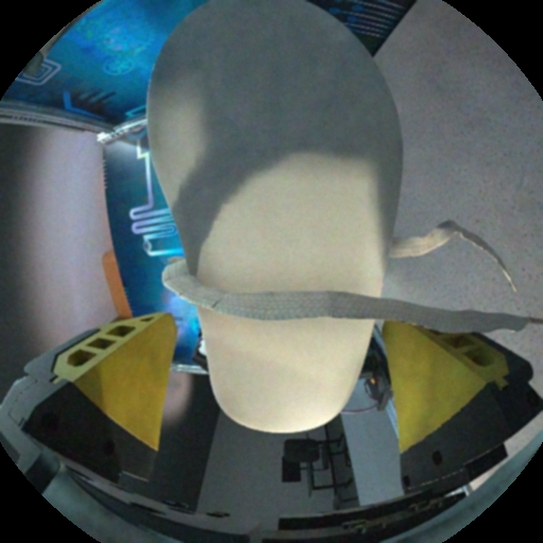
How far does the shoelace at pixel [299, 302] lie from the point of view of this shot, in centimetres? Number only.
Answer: 5.6
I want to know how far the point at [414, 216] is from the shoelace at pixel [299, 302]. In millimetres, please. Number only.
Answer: 403
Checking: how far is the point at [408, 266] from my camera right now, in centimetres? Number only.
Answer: 38.2
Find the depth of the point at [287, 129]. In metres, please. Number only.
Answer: 0.067
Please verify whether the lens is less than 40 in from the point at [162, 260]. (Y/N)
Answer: Y
